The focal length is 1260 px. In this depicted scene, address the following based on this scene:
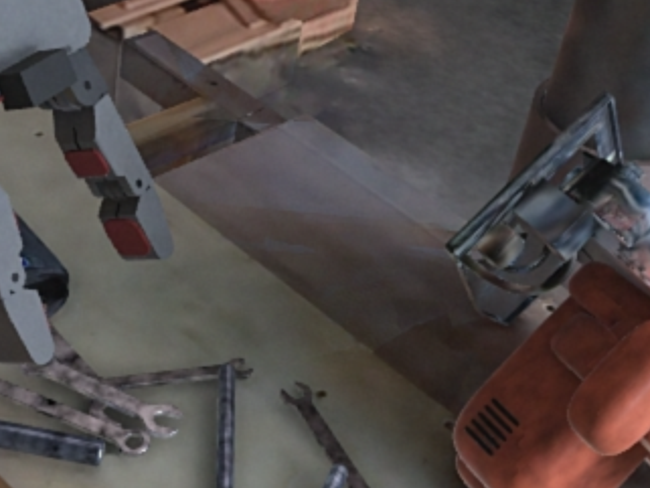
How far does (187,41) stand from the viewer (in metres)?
2.45

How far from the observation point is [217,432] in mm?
864

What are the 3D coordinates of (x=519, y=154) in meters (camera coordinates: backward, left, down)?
(-1.193, -0.186, -0.085)

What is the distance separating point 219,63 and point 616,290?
1.78m

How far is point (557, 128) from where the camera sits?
44.71 inches

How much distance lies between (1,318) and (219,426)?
17.5 cm

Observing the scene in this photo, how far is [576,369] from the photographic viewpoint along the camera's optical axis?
752mm

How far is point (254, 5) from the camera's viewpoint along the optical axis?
8.429ft

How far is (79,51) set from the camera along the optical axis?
81.0cm

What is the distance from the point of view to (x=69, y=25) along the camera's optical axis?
0.80 meters

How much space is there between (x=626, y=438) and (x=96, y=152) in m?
0.38

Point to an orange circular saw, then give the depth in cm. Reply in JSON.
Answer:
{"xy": [626, 379], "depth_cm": 68.7}

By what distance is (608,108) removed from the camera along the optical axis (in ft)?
2.52

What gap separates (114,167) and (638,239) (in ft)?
1.12

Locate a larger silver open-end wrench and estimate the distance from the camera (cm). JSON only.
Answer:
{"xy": [57, 373], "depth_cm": 87.7}

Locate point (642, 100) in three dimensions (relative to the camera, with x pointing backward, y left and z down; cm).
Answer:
(-107.4, -27.6, -12.5)

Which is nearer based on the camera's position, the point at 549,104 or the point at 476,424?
the point at 476,424

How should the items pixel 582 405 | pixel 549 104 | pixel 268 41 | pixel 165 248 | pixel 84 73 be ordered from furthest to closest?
pixel 268 41 > pixel 549 104 > pixel 165 248 > pixel 84 73 > pixel 582 405

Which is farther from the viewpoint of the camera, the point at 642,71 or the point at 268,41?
the point at 268,41
